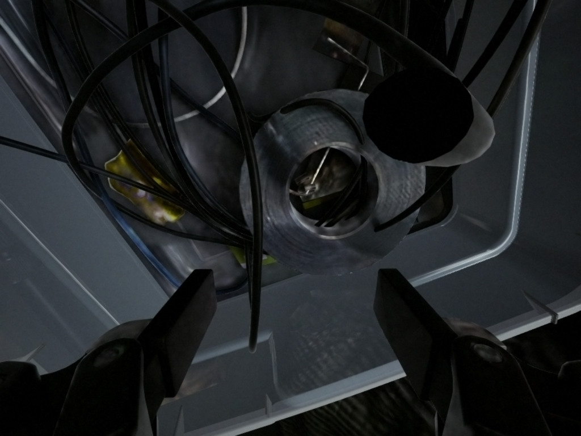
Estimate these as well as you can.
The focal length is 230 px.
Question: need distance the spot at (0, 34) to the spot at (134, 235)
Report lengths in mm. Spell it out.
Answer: One hundred seventy-six millimetres.

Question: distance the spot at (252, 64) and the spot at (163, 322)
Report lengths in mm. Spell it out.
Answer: Two hundred thirteen millimetres.

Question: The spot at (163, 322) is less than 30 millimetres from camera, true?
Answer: No.

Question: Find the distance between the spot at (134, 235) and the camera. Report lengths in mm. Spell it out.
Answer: Two hundred twenty-two millimetres.

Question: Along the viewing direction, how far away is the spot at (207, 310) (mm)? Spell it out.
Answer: Eighty-six millimetres.

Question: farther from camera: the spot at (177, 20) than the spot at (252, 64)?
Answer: No.

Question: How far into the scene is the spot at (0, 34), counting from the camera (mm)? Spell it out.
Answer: One hundred seventy millimetres.

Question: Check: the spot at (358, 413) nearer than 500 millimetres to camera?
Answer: Yes.

